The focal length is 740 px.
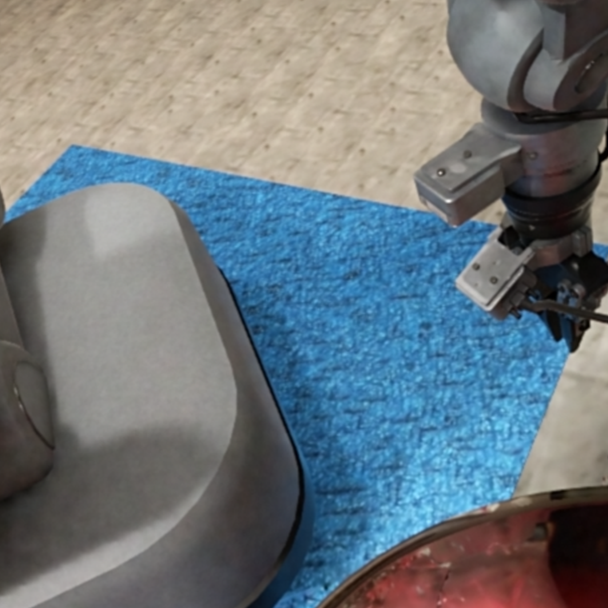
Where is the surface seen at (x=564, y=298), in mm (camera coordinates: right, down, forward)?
(194, -1, 558)

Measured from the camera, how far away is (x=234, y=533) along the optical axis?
2.143ft

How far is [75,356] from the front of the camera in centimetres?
75.7

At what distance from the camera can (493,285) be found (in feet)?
1.751

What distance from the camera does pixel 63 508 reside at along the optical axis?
636mm

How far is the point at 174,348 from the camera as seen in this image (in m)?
0.730

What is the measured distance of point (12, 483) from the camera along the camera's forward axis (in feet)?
2.127

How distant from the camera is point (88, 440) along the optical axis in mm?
675

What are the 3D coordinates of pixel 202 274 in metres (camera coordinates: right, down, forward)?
(-0.115, -0.029, 0.838)

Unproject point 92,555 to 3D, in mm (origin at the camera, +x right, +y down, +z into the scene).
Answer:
(-179, 214, 610)

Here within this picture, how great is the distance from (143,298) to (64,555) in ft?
0.928

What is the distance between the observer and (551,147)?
456 millimetres

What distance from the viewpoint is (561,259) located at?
52.9cm

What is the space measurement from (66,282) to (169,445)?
0.285m
